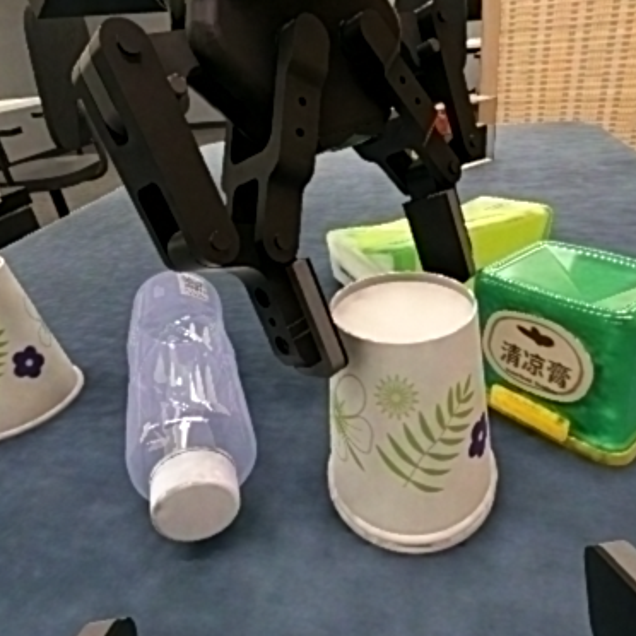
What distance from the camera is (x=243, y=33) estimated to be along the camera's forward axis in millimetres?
137

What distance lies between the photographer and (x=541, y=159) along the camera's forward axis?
25.68 inches

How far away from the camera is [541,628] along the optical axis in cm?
16.1

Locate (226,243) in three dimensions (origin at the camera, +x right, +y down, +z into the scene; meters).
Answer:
(-0.022, -0.019, 0.130)

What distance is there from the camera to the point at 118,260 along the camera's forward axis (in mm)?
513

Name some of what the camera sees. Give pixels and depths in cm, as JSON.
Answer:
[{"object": "translucent plastic bottle", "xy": [206, 392], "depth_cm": 21.7}, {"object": "green box", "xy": [561, 330], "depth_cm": 20.7}, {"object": "white paper cup", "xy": [387, 484], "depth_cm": 18.2}]

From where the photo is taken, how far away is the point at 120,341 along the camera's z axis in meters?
0.37

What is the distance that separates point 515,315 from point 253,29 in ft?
0.52

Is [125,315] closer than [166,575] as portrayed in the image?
No

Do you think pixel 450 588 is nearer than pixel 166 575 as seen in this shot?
Yes

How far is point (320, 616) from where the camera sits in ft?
0.58

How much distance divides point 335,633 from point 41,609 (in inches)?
4.44

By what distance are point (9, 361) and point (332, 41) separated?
9.37 inches

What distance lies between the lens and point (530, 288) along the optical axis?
0.22m

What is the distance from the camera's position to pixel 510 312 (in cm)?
22.6

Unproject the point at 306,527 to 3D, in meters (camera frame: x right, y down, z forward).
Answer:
(-0.003, 0.088, 0.211)

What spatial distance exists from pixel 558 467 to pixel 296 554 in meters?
0.12
